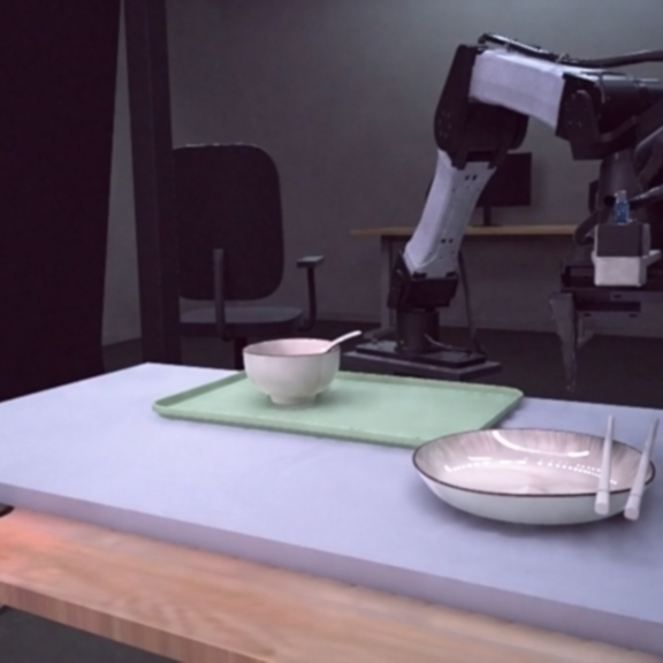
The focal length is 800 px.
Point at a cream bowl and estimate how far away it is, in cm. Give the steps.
Position in the image: (291, 364)
Edge pixels: (246, 371), (338, 371)
Apparent size = 338 - 246 = 92 px
Physical size ~ 10.8 cm
Depth = focal length * physical size / apparent size = 800 * 10.8 / 92 = 93.9 cm
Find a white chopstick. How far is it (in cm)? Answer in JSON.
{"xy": [644, 465], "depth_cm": 59.2}
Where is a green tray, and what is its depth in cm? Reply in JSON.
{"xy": [424, 418], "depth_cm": 87.4}
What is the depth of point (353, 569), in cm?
54.1
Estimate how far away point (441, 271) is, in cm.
109.7
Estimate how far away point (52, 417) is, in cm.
93.8
